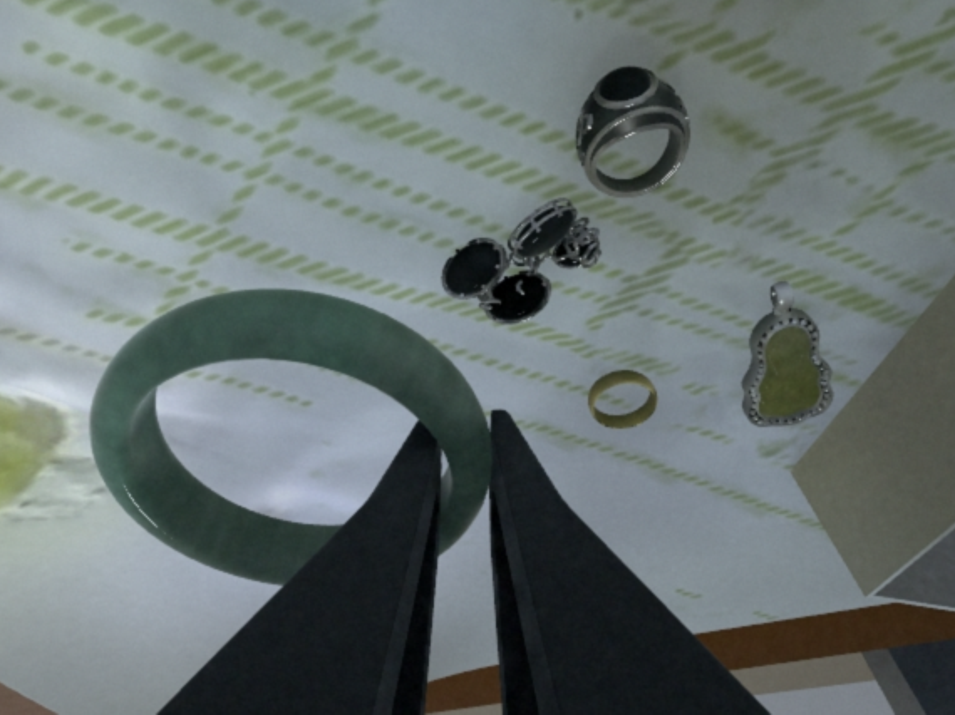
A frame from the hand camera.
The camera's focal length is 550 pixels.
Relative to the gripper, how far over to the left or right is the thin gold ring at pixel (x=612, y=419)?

Right: 5 centimeters.

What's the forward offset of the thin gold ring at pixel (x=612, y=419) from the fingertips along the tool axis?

6 centimeters.

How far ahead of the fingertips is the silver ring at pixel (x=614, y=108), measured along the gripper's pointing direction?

4 centimeters.

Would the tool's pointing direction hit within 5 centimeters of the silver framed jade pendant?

No.

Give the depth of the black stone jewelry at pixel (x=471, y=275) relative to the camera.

15 centimeters.

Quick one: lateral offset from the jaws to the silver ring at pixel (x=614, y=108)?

Right: 3 centimeters.

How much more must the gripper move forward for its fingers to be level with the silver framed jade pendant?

5 centimeters.

